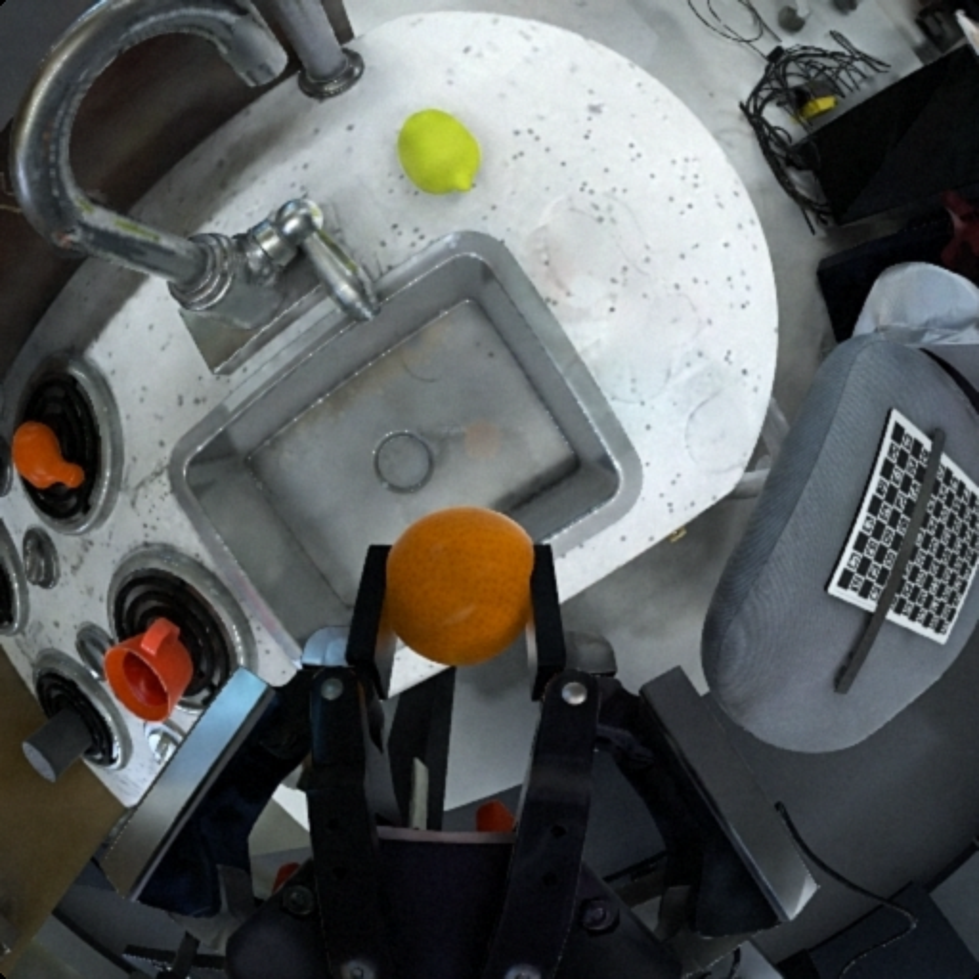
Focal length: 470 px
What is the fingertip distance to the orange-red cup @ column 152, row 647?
0.230 m
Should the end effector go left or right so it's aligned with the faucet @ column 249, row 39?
left
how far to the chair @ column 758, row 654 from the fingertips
0.415 m
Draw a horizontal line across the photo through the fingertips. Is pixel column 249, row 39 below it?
no
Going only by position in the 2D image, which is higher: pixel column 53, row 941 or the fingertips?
the fingertips
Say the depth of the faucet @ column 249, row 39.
0.086 m
